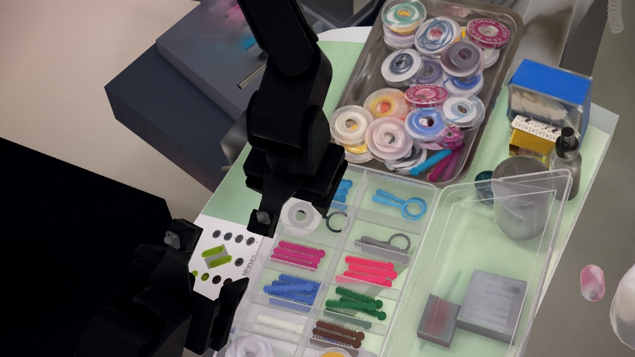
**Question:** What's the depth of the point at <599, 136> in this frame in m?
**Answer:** Depth: 1.46 m.

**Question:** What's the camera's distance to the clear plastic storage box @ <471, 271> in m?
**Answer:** Around 1.31 m.

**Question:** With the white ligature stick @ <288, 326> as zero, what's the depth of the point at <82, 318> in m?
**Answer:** Roughly 0.74 m.

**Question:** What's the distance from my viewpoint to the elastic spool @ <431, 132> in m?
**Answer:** It's 1.46 m away.

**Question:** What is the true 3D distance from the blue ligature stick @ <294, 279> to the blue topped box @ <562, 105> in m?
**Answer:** I'd say 0.38 m.

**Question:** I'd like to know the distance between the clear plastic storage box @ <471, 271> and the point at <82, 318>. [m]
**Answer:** Around 1.02 m, point to point.

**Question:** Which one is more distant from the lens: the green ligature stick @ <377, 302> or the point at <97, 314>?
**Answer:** The farther one is the green ligature stick @ <377, 302>.

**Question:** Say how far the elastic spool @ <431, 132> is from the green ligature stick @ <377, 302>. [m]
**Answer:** About 0.22 m.

